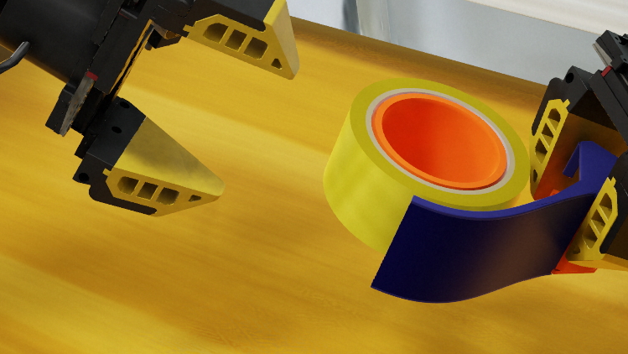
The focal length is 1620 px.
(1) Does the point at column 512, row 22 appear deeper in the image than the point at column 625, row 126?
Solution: Yep
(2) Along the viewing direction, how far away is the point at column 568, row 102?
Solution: Around 33 inches
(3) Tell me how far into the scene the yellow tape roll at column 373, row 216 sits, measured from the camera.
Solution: Around 32 inches
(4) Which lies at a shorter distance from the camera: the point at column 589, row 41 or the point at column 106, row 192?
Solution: The point at column 106, row 192
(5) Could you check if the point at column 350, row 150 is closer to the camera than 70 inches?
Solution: Yep
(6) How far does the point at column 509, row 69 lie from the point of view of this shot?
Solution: Around 76 inches
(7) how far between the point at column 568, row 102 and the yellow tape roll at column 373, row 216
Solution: Around 5 inches
